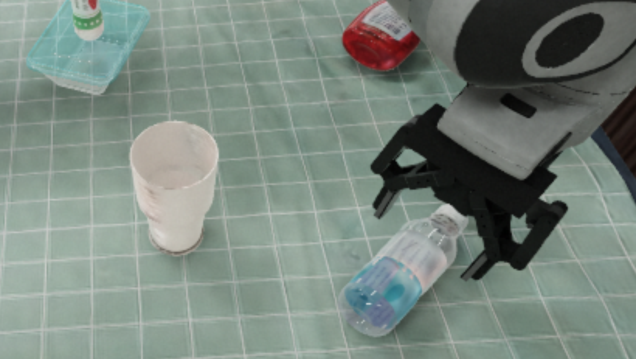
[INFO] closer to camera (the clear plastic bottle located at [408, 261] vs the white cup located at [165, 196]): white cup
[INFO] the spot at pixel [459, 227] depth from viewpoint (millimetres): 645
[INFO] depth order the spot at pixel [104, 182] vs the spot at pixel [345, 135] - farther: spot at pixel [345, 135]
